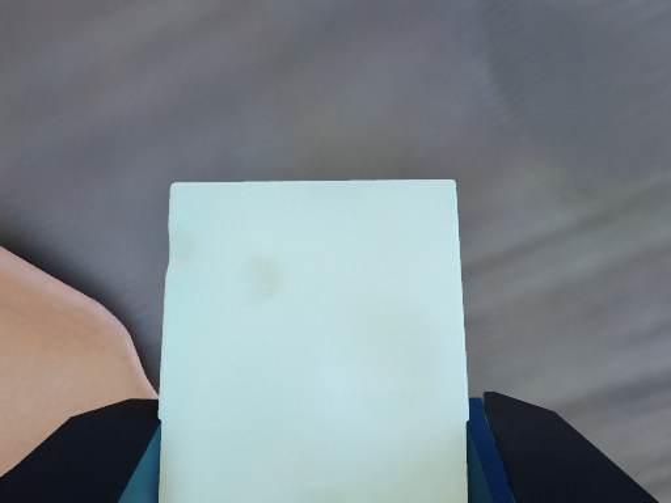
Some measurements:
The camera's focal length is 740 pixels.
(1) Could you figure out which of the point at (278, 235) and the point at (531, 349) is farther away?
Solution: the point at (531, 349)
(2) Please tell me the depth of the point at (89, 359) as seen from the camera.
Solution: 0.166m
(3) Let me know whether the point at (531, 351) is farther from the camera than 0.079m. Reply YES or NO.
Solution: YES
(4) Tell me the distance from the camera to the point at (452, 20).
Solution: 0.144m
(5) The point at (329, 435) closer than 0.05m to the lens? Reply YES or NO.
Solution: NO
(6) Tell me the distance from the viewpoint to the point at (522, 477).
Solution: 0.072m
